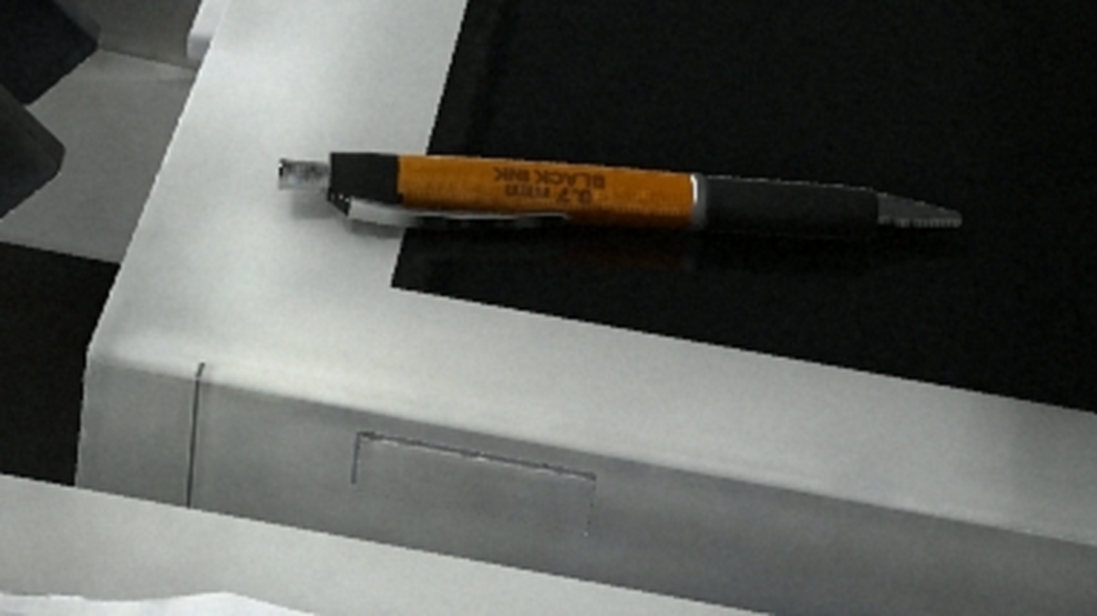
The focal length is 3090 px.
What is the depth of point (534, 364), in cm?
59.9
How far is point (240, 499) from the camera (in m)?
0.604
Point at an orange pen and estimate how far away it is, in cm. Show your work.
Position in the image: (727, 214)
Endpoints: (398, 180), (961, 223)
Size in the image = √((961 - 398)² + (223 - 180)²) = 565 px
Real size ≈ 11.6 cm
Depth = focal length · real size / size in the image = 3090 · 11.6 / 565 = 63.4 cm
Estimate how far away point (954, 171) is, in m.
0.659
